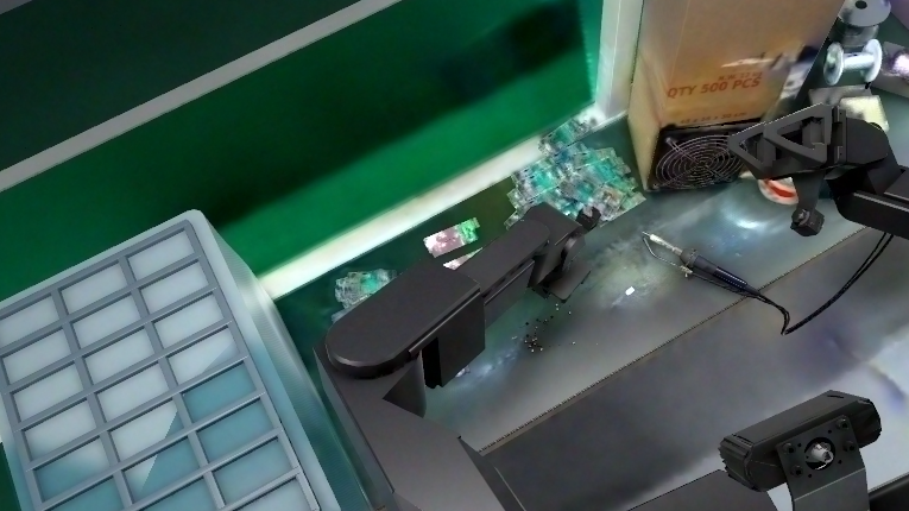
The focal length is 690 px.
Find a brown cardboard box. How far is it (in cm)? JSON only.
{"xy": [712, 20], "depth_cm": 81.6}
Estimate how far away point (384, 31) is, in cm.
130.0
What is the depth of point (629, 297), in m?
1.064
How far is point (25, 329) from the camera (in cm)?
81.4
